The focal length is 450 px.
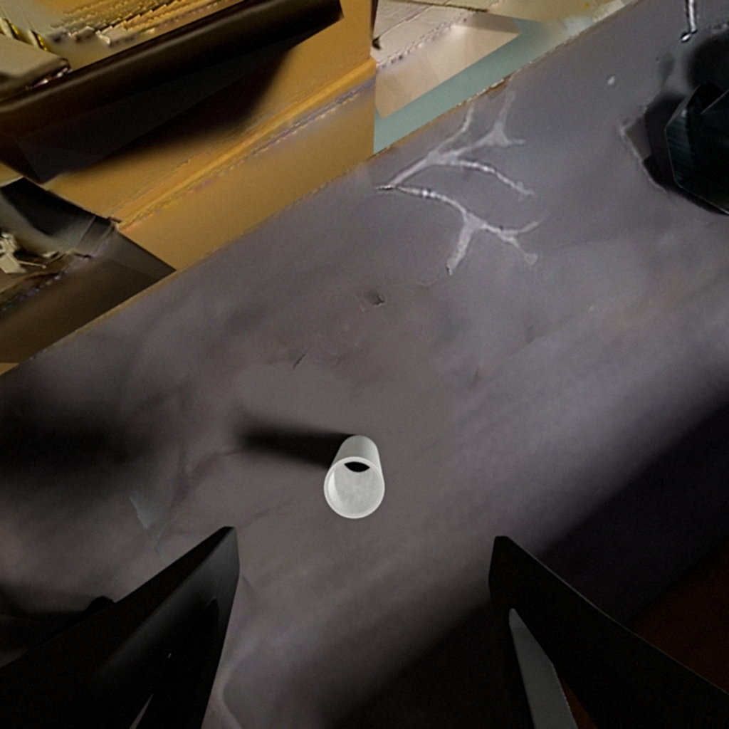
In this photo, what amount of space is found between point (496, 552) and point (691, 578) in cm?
29.8

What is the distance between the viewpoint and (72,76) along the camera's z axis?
0.307m

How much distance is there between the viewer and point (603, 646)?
61 millimetres

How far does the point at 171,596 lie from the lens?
0.231ft

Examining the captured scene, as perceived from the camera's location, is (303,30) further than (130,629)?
Yes

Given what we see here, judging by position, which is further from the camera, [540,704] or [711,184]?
[711,184]

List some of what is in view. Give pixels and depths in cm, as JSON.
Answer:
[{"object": "white tube", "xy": [352, 503], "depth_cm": 22.6}]

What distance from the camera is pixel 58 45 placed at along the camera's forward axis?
714 mm

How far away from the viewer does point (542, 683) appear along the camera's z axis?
0.083m

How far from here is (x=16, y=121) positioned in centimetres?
31.1

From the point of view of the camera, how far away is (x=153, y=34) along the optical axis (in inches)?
28.28

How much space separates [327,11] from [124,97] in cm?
18.5

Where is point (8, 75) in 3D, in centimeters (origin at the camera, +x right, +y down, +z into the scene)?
(-25.7, -20.9, 32.2)

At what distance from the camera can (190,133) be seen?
1.903ft

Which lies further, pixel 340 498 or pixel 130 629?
pixel 340 498

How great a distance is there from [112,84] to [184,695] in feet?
1.297

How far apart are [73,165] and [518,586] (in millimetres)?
546

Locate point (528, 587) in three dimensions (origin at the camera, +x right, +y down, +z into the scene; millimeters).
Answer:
(30, 40, 80)
